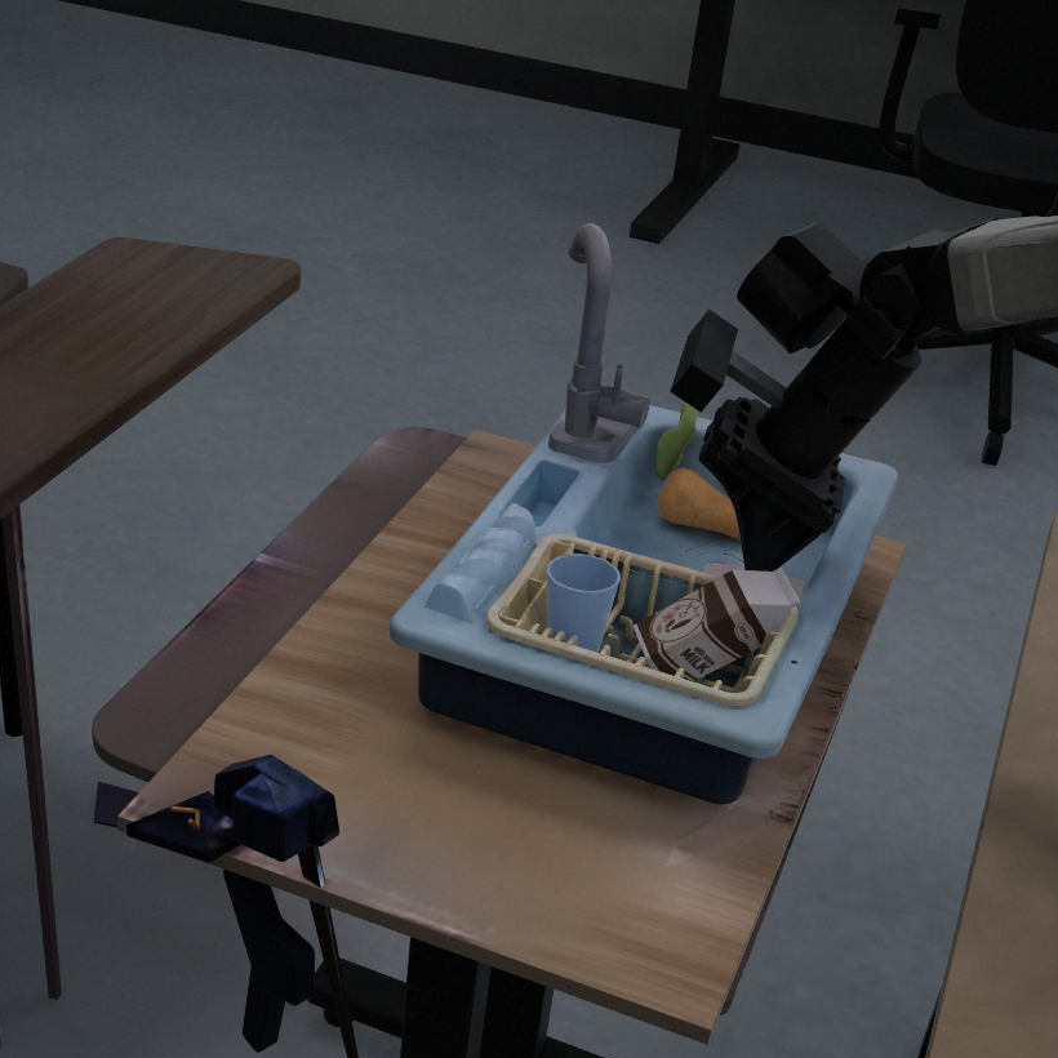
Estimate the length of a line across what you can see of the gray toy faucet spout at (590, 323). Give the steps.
True size ≈ 12.4 cm
Endpoints: (589, 223), (592, 390)
Apparent size = √((592 - 589)² + (390 - 223)²) = 167 px
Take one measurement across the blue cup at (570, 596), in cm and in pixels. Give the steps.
True size ≈ 4.4 cm
Endpoints: (547, 590), (611, 608)
Apparent size = √((611 - 547)² + (608 - 590)²) = 66 px
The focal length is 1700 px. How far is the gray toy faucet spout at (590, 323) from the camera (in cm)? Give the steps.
Depth = focal length × true size / apparent size = 1700 × 12.4 / 167 = 126.2 cm
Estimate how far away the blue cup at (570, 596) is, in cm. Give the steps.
Depth = focal length × true size / apparent size = 1700 × 4.4 / 66 = 113.3 cm
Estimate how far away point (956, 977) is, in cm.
104.6
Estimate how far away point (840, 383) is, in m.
1.106
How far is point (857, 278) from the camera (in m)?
1.096
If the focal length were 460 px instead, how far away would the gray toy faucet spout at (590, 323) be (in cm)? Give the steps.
Depth = focal length × true size / apparent size = 460 × 12.4 / 167 = 34.2 cm
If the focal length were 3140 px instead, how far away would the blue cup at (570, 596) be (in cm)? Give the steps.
Depth = focal length × true size / apparent size = 3140 × 4.4 / 66 = 209.3 cm
